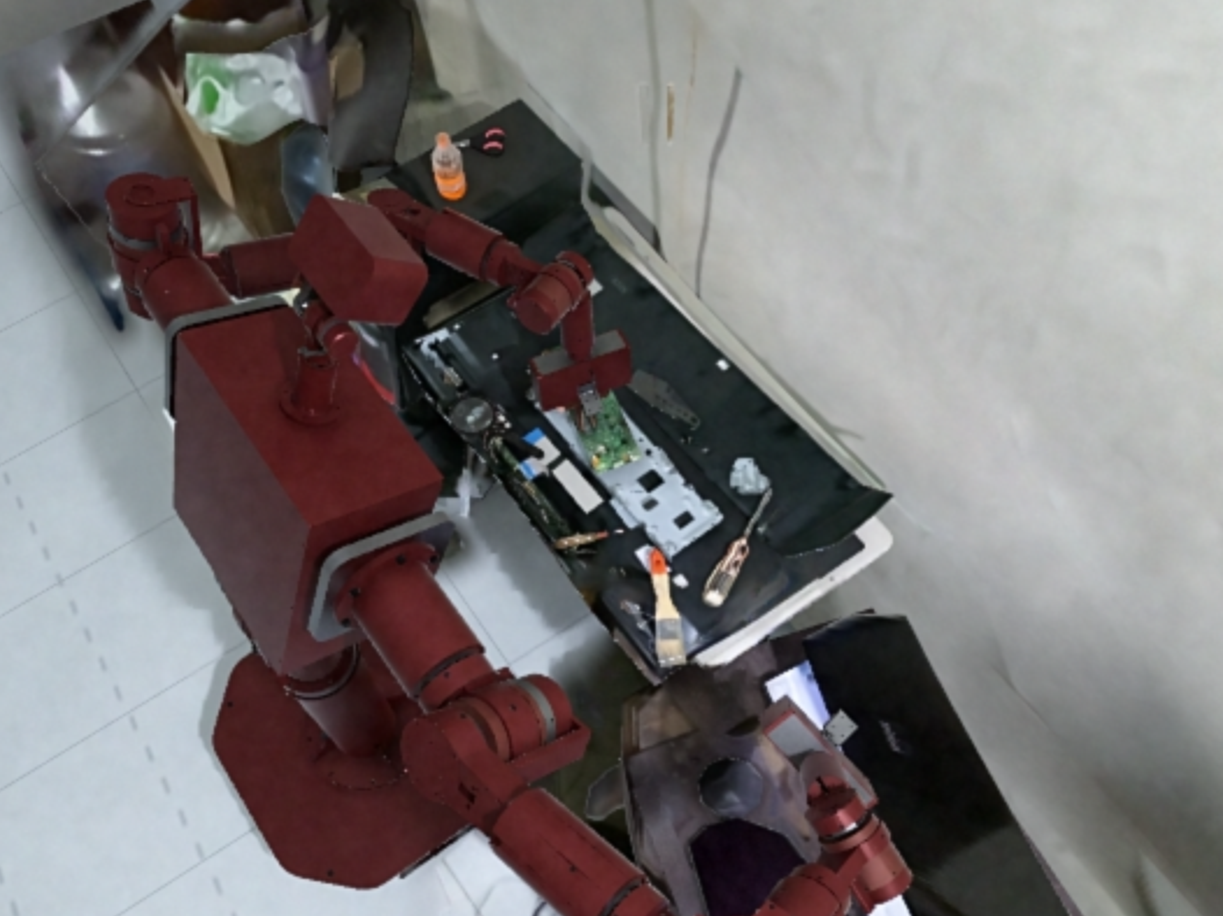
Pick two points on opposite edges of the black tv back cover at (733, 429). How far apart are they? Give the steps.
Real size ≈ 74.1 cm
Opposite edges: (528, 237), (847, 536)
Size in pixels = sqrt((847 - 528)^2 + (536 - 237)^2) = 437 px
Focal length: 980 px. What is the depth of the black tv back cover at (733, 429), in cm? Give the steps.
Distance from the camera = focal length * real size / size in pixels = 980 * 74.1 / 437 = 166.2 cm
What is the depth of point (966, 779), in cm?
140.9
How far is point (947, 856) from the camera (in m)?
1.334
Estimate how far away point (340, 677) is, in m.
1.521
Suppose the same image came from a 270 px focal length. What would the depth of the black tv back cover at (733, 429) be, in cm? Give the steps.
Distance from the camera = focal length * real size / size in pixels = 270 * 74.1 / 437 = 45.8 cm
